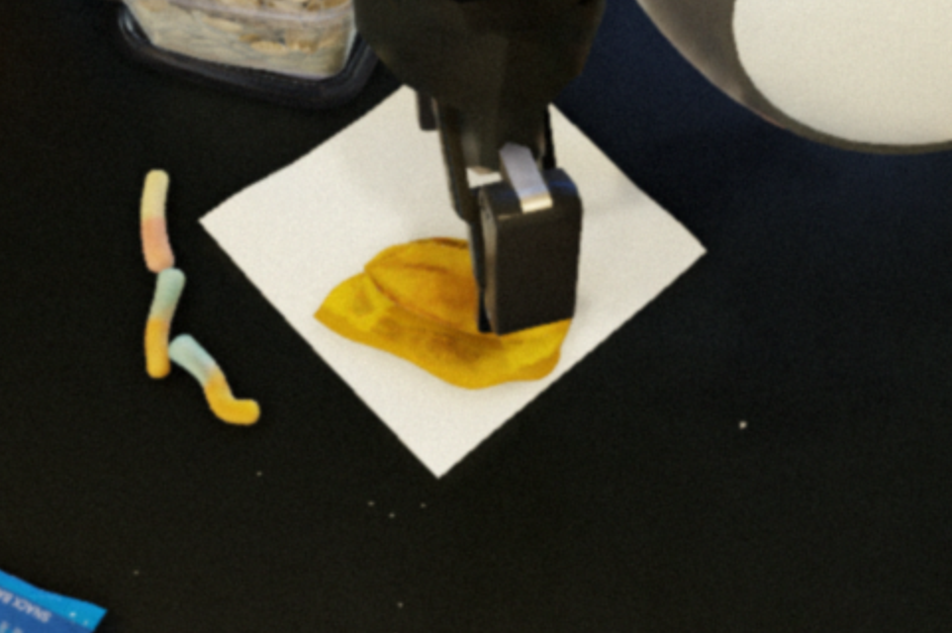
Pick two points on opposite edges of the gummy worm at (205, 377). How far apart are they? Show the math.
Physical size ≈ 5.0 cm
Opposite edges: (171, 342), (249, 423)
Size in pixels = √((249 − 171)² + (423 − 342)²) = 112 px
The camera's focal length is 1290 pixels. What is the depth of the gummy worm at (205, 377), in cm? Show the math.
Distance = focal length × physical size ÷ size in pixels = 1290 × 5.0 ÷ 112 = 57.6 cm
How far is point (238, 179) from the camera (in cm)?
60.4
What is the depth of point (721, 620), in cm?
53.2
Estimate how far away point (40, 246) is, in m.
0.578
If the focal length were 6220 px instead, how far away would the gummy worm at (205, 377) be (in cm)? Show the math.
Distance = focal length × physical size ÷ size in pixels = 6220 × 5.0 ÷ 112 = 277.7 cm
